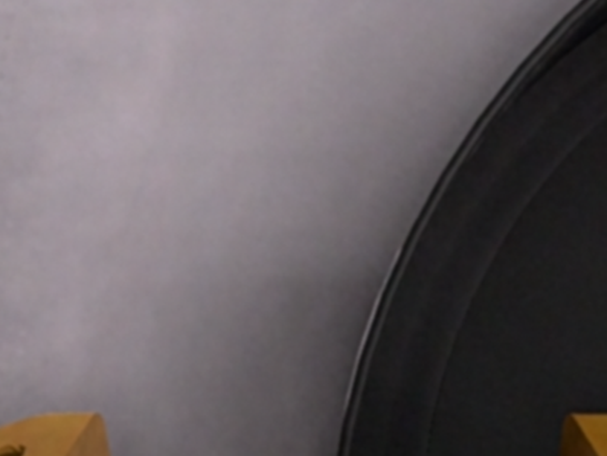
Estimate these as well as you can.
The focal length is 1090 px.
Seen from the camera, the surface at (241,255) lies at a depth of 13.3 centimeters.
Measured point to point, the surface at (223,34) and the surface at (383,217) are 3.0 centimeters apart.
The surface at (223,34) has a depth from the camera of 13.6 centimeters.
The distance between the lens and the surface at (441,130) is 13.3 centimeters.
The camera is separated from the surface at (6,66) by 13.7 centimeters.
The surface at (406,55) has a depth from the camera of 13.4 centimeters.
